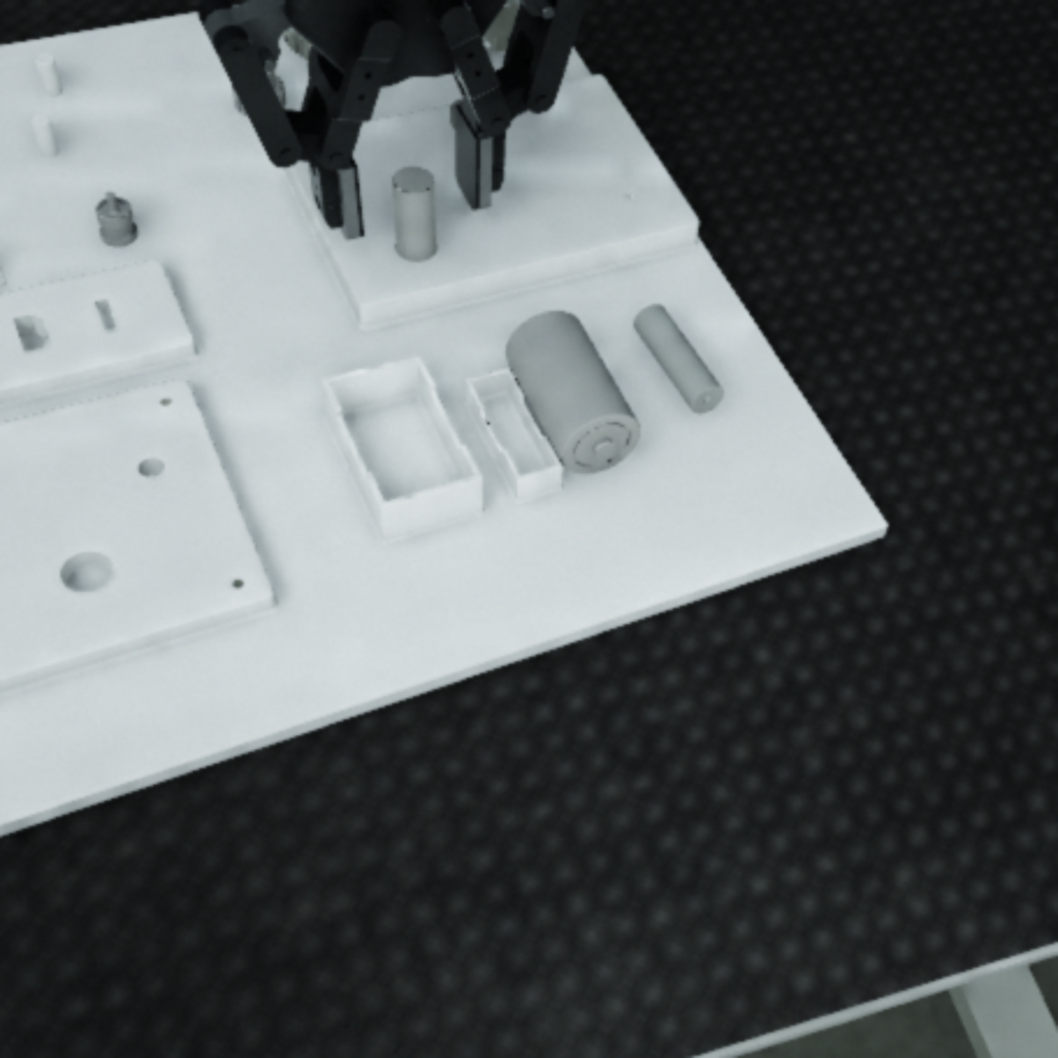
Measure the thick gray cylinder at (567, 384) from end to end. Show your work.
True size ≈ 6.5 cm
Opposite edges: (531, 318), (613, 466)
Size in the image = √((613 − 531)² + (466 − 318)²) = 169 px
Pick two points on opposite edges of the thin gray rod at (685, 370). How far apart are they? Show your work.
True size ≈ 5.1 cm
Opposite edges: (642, 310), (713, 408)
Size in the image = √((713 − 642)² + (408 − 310)²) = 121 px
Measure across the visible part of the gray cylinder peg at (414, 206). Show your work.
True size ≈ 3.9 cm
Opposite edges: (412, 167), (417, 262)
Size in the image = √((417 − 412)² + (262 − 167)²) = 95 px
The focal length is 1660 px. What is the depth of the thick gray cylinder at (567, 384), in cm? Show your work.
Depth = focal length × true size / size in the image = 1660 × 6.5 / 169 = 63.8 cm
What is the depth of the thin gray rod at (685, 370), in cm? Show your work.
Depth = focal length × true size / size in the image = 1660 × 5.1 / 121 = 70.0 cm
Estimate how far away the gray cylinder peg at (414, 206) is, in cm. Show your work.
Depth = focal length × true size / size in the image = 1660 × 3.9 / 95 = 68.1 cm
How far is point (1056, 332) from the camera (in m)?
0.732
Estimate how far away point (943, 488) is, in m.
0.670
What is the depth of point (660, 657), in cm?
60.3
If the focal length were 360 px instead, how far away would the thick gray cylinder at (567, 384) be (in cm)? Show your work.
Depth = focal length × true size / size in the image = 360 × 6.5 / 169 = 13.8 cm
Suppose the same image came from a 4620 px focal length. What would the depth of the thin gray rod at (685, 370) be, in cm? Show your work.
Depth = focal length × true size / size in the image = 4620 × 5.1 / 121 = 194.7 cm
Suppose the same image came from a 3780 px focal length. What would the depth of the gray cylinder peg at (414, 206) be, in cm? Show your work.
Depth = focal length × true size / size in the image = 3780 × 3.9 / 95 = 155.2 cm
